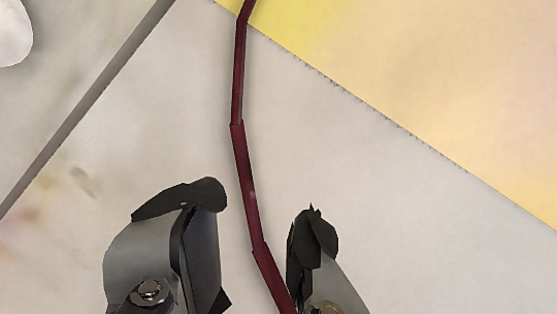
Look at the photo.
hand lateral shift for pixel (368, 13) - right 6 cm
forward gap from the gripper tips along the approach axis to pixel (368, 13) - 12 cm
